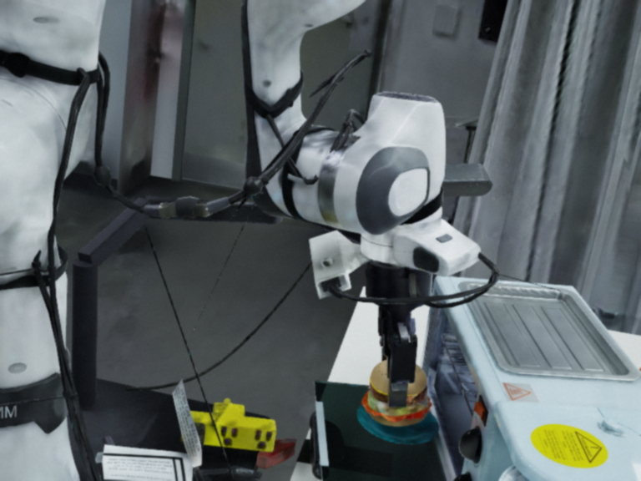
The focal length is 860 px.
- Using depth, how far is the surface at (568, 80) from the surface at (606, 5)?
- 0.7 ft
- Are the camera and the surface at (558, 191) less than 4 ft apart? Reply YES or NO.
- NO
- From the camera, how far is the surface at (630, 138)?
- 8.1 ft
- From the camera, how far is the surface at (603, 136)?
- 8.4 ft
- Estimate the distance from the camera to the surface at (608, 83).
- 8.2 ft
